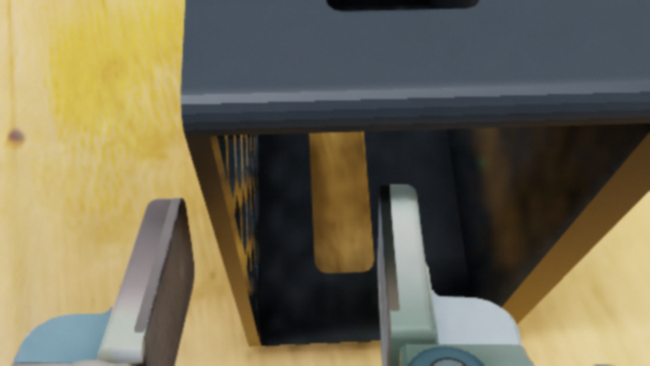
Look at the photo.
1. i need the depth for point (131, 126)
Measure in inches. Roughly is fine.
10 in
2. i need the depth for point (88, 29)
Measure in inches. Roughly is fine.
11 in
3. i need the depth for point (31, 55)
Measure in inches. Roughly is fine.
10 in
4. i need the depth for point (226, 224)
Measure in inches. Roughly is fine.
5 in
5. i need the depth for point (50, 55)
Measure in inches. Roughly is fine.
10 in
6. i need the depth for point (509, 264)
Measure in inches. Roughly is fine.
7 in
